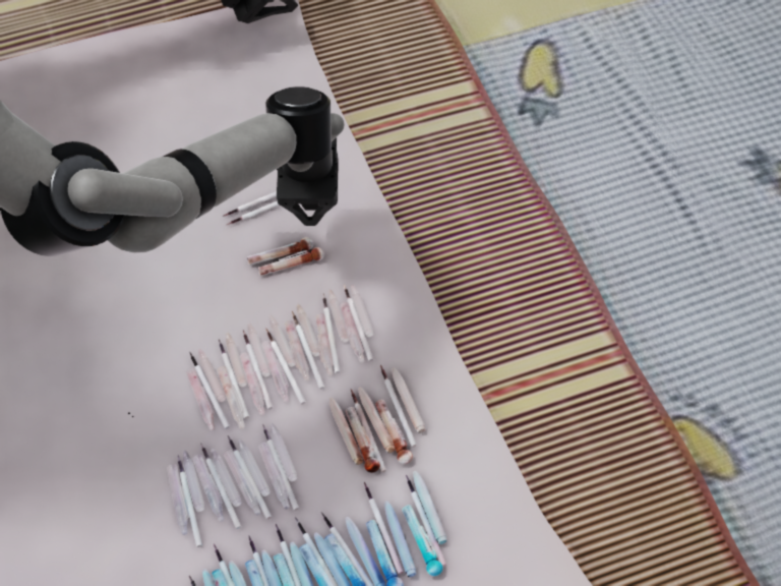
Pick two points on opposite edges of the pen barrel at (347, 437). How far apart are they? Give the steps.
Real size ≈ 8.4 cm
Edges: (330, 397), (359, 463)
Size in pixels = √((359 − 330)² + (463 − 397)²) = 72 px
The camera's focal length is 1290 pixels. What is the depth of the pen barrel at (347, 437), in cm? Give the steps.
Depth = focal length × real size ÷ size in pixels = 1290 × 8.4 ÷ 72 = 150.5 cm
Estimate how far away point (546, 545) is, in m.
1.35
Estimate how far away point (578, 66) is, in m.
1.74
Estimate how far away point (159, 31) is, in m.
1.75
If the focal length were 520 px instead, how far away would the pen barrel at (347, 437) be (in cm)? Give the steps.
Depth = focal length × real size ÷ size in pixels = 520 × 8.4 ÷ 72 = 60.7 cm
